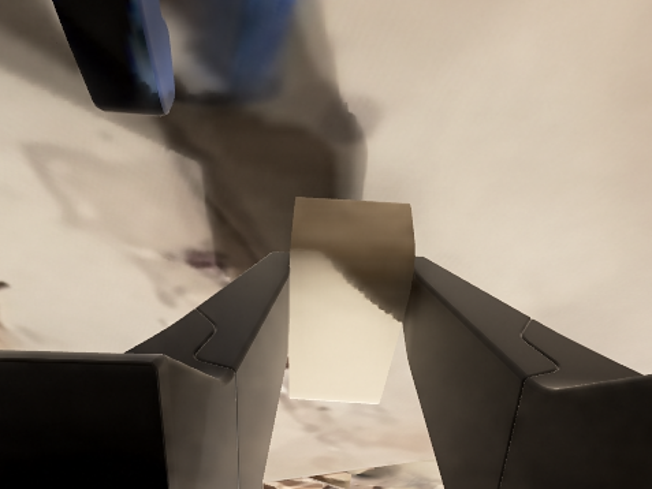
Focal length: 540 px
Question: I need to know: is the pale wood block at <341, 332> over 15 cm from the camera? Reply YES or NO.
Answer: NO.

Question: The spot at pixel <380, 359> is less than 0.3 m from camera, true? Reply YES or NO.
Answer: YES.

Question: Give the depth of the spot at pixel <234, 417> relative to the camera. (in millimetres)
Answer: 62 mm.

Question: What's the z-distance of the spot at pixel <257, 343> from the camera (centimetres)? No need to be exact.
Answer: It's roughly 7 cm from the lens.

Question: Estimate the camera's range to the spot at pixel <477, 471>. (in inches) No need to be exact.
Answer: The depth is 3 in.

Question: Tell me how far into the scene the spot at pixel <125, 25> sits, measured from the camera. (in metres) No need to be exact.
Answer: Its depth is about 0.07 m.

